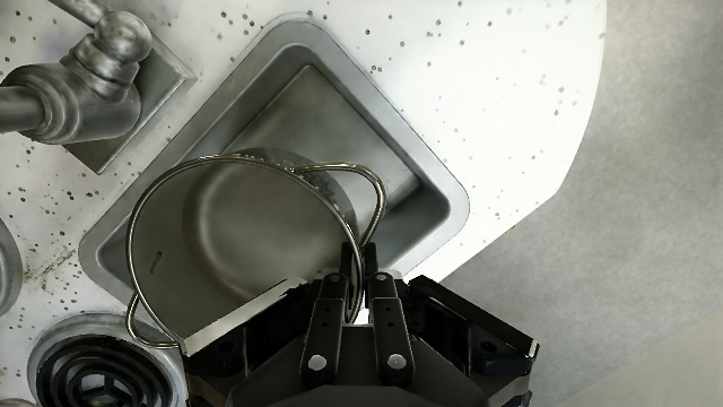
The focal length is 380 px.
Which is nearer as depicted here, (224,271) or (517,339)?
(517,339)

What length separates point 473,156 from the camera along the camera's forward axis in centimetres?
26.3

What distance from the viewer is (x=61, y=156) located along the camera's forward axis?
0.851ft

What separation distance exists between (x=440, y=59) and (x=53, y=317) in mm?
353

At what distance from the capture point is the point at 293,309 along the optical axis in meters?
0.170

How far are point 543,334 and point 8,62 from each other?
113.1 cm

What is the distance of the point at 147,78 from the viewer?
22.7 cm

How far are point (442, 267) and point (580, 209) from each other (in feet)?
2.452

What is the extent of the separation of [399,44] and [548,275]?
881 mm

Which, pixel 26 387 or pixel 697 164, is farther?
pixel 697 164

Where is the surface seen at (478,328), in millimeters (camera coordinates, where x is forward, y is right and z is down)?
(143, 44, 47)

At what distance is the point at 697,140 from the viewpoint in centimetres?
83.6

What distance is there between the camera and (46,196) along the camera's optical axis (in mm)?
269

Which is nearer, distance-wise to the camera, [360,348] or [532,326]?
[360,348]

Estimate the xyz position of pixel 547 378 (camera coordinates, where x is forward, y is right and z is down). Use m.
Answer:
(1.059, 0.519, 0.487)

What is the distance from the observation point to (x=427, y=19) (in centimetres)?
23.3

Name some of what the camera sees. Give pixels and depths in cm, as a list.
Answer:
- tap lever [115, 40]: 18.6 cm

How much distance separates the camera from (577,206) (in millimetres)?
885
